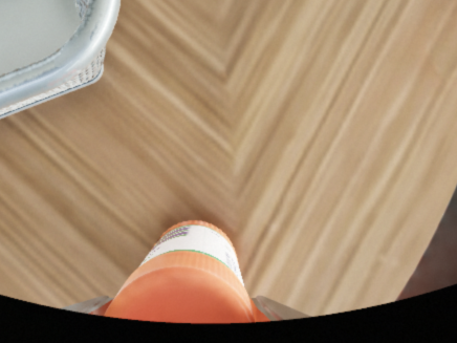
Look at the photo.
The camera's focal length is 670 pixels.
* **tool tip to the grey mesh pen holder at (14, 25):** 123 millimetres.
